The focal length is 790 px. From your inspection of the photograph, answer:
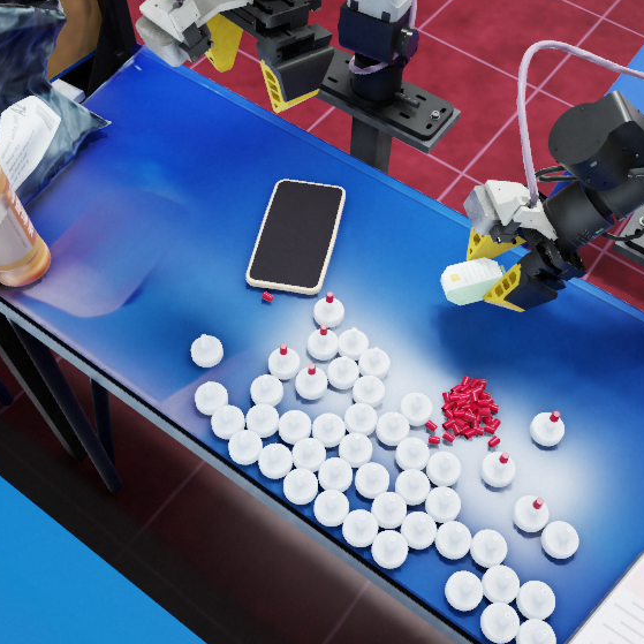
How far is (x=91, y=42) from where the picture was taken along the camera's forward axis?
1055mm

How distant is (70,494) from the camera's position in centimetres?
153.6

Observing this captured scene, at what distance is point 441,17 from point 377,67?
5.091ft

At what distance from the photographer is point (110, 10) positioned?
1.014 meters

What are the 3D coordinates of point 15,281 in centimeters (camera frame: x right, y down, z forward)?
(-32.7, -4.3, 84.6)

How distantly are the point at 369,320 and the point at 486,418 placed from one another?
163 mm

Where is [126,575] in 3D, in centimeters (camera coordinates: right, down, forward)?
(-36.0, 46.7, 145.7)

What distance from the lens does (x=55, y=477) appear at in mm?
1554

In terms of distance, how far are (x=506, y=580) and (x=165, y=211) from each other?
1.795 feet

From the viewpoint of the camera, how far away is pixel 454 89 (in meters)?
2.168

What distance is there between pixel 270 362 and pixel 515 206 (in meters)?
0.288

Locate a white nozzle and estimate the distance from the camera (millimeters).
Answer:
(278, 461), 743 millimeters

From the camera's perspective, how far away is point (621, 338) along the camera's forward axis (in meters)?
0.841

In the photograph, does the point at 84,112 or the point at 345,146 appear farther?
the point at 345,146

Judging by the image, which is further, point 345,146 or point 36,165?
point 345,146

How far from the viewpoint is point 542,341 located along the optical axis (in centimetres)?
83.6

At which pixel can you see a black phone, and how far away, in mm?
(312, 229), 896 mm

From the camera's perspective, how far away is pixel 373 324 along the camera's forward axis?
2.767 feet
